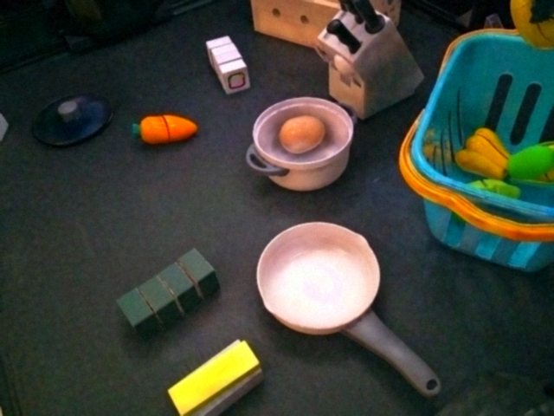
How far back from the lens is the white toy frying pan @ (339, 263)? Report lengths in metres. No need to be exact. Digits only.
0.49
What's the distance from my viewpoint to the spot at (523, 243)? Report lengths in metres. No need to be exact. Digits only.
0.49
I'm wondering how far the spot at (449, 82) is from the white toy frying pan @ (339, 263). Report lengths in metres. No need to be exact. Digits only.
0.21
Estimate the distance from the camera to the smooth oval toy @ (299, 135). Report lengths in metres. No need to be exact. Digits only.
0.57
